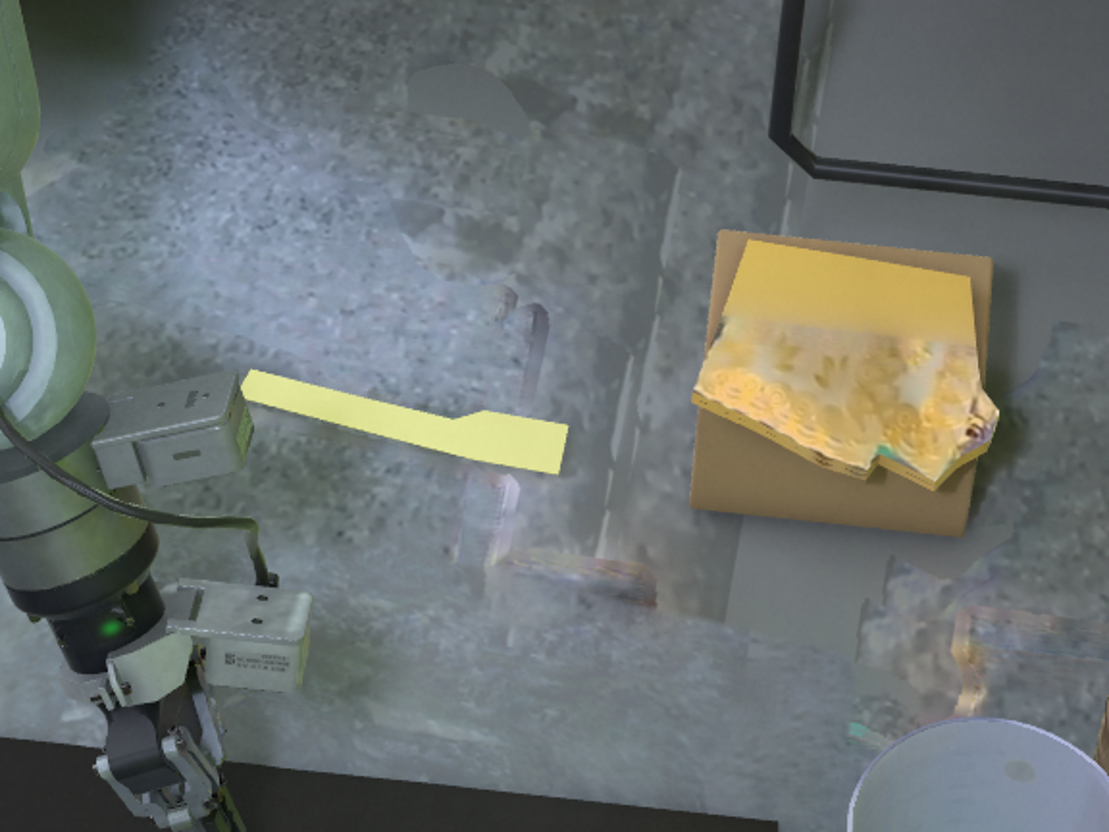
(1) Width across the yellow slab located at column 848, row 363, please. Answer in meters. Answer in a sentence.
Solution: The yellow slab located at column 848, row 363 is approximately 0.13m in width.
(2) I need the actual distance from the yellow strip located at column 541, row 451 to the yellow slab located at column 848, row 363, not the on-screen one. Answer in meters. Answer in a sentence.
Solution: The vector from the yellow strip located at column 541, row 451 to the yellow slab located at column 848, row 363 has a length of 0.17m.
